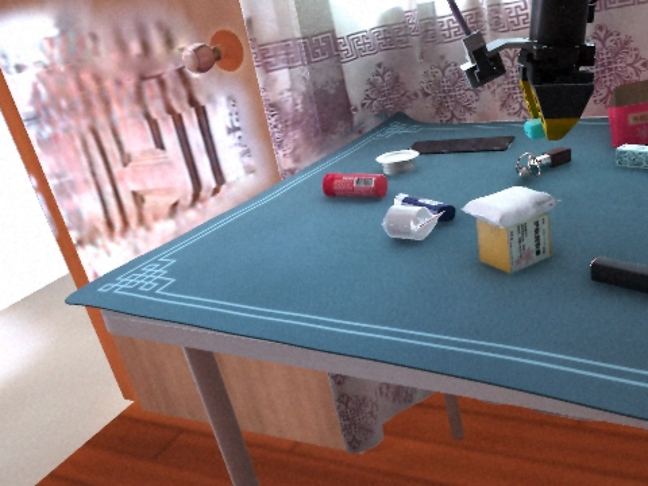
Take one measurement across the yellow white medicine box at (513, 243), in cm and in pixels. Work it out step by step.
Physical size: about 6.7 cm
Edge pixels: (479, 247), (550, 240)
Apparent size = sqrt((550 - 479)^2 + (247 - 240)^2) = 71 px
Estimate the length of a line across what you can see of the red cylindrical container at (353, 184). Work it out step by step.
Physical size: about 7.9 cm
Edge pixels: (332, 184), (387, 184)
Apparent size = 387 - 332 = 55 px
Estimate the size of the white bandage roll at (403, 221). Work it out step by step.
Physical size: about 5.9 cm
Edge pixels: (383, 219), (435, 225)
Apparent size = sqrt((435 - 383)^2 + (225 - 219)^2) = 52 px
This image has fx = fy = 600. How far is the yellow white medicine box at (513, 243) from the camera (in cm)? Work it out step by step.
Distance from the camera = focal length * physical size / apparent size = 600 * 6.7 / 71 = 56.6 cm
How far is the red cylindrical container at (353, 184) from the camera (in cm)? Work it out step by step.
Distance from the camera = focal length * physical size / apparent size = 600 * 7.9 / 55 = 86.2 cm
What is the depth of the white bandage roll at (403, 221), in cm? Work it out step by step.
Distance from the camera = focal length * physical size / apparent size = 600 * 5.9 / 52 = 68.1 cm
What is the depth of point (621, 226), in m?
0.63
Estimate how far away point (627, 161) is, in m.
0.80
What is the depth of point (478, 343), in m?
0.47
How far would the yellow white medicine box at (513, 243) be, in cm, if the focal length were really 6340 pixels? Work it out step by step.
Distance from the camera = focal length * physical size / apparent size = 6340 * 6.7 / 71 = 598.3 cm
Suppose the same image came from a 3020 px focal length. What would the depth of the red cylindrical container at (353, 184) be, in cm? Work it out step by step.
Distance from the camera = focal length * physical size / apparent size = 3020 * 7.9 / 55 = 433.8 cm
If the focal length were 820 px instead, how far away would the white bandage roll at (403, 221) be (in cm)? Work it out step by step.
Distance from the camera = focal length * physical size / apparent size = 820 * 5.9 / 52 = 93.0 cm
